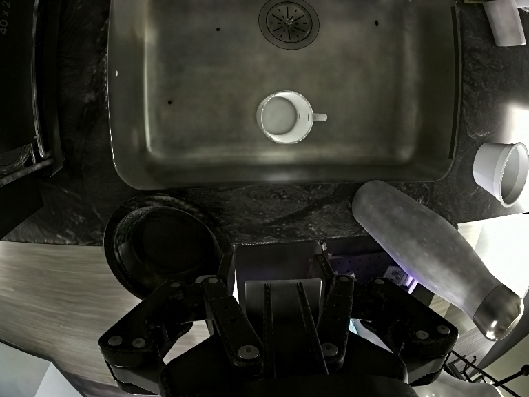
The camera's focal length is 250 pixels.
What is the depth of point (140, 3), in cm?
29.8
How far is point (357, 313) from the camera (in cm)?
11.7
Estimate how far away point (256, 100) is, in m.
0.415
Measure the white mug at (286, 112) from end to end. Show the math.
Physical size ≈ 7.8 cm
Edge pixels: (271, 94), (305, 136)
Apparent size = sqrt((305 - 271)^2 + (136 - 94)^2) = 54 px
